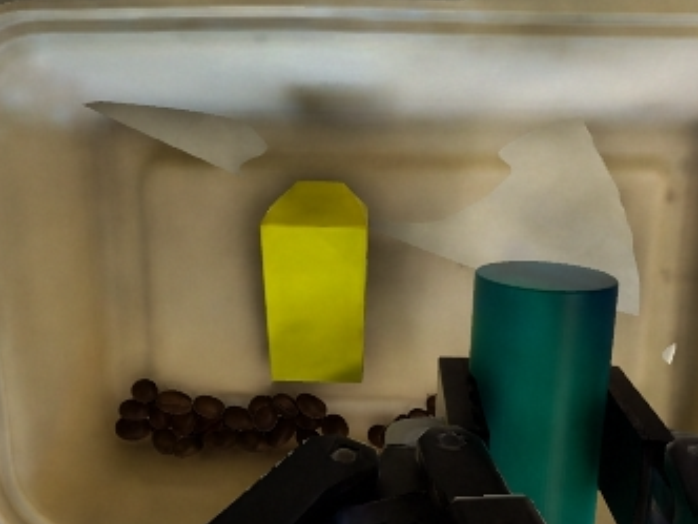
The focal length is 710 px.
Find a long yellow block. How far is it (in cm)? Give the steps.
Pixel: (308, 301)
Edge pixels: (314, 181), (314, 380)
Apparent size = 380 − 181 = 199 px
Real size ≈ 6.3 cm
Depth = focal length × real size / apparent size = 710 × 6.3 / 199 = 22.5 cm
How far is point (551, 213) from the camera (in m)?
0.213
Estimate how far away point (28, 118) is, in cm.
19.6
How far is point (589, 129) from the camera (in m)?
0.216
